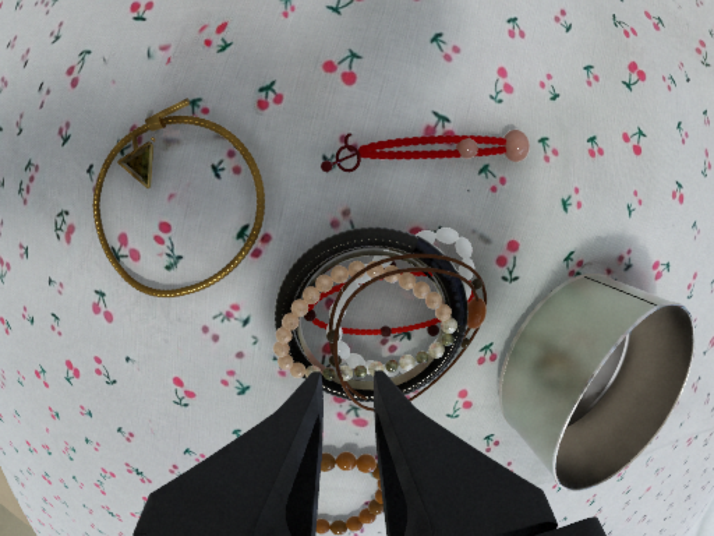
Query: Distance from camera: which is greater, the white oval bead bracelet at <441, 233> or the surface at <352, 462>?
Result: the surface at <352, 462>
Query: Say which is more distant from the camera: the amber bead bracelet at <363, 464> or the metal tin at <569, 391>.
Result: the amber bead bracelet
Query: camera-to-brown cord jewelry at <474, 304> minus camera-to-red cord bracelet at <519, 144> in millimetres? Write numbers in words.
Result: twenty-two millimetres
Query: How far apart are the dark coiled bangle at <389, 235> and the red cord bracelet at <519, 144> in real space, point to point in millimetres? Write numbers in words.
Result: sixty-five millimetres
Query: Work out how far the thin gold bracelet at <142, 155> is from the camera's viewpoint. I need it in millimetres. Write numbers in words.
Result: one hundred eight millimetres
